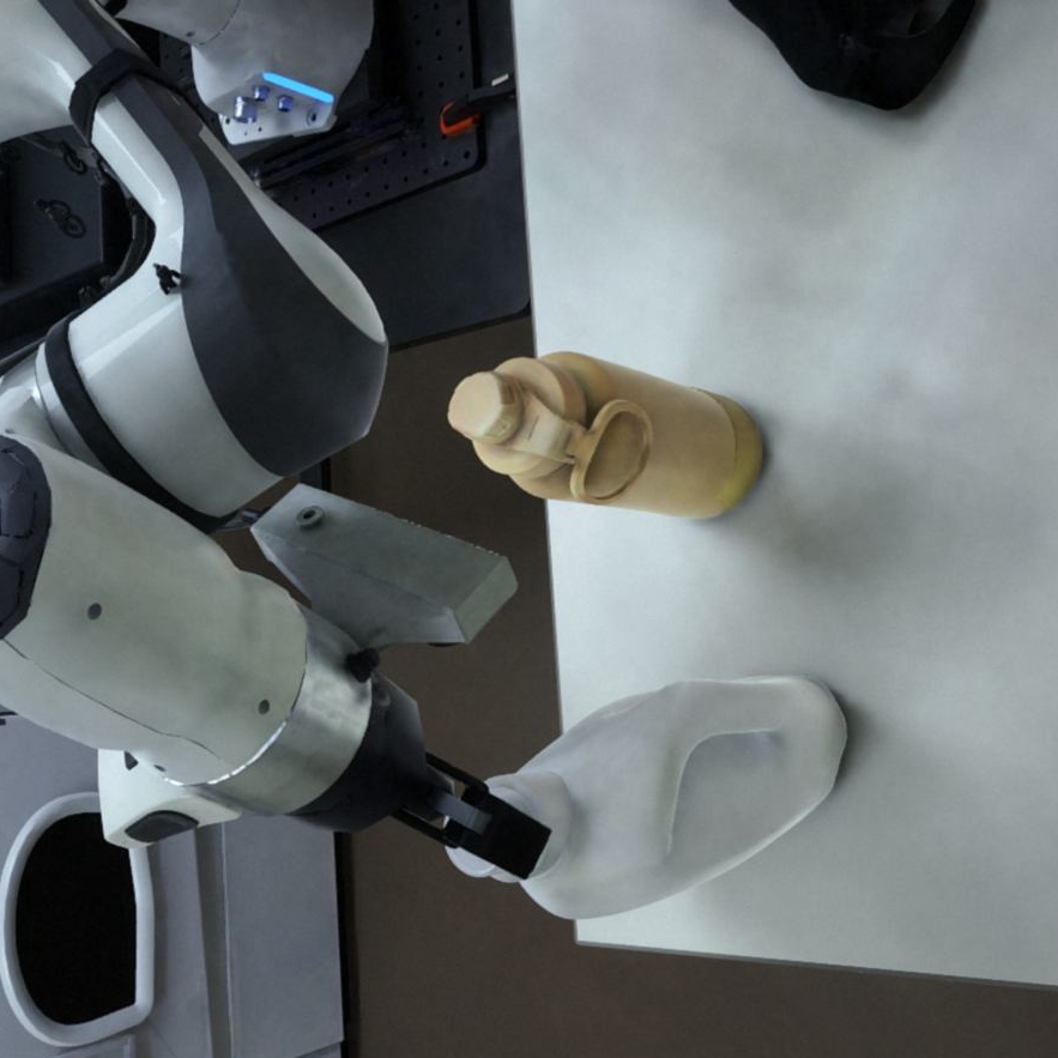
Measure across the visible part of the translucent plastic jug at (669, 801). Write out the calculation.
Real size ≈ 11.9 cm
Endpoints: (627, 696), (702, 882)
Apparent size = √((702 − 627)² + (882 − 696)²) = 201 px
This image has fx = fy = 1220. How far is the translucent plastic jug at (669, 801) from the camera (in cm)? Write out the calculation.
Distance = focal length × real size / apparent size = 1220 × 11.9 / 201 = 72.2 cm
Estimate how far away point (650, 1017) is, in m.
1.976
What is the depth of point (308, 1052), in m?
2.247
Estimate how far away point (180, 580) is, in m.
0.411
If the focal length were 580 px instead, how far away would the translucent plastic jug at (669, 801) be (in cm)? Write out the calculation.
Distance = focal length × real size / apparent size = 580 × 11.9 / 201 = 34.3 cm
